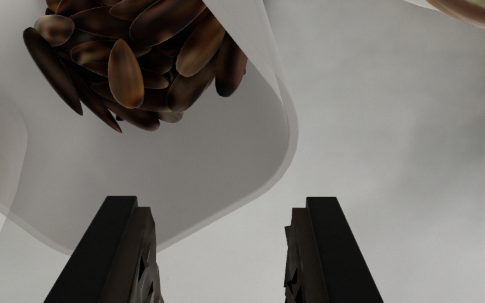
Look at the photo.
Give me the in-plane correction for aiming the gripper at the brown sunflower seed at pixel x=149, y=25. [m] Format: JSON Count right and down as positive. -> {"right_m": -0.019, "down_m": -0.024}
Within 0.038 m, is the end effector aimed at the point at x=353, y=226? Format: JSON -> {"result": false}
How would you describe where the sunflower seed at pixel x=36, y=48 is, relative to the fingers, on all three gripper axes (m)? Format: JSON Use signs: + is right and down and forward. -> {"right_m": -0.049, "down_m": -0.017, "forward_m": 0.071}
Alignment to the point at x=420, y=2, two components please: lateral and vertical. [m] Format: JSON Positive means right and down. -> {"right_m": 0.036, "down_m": -0.032}
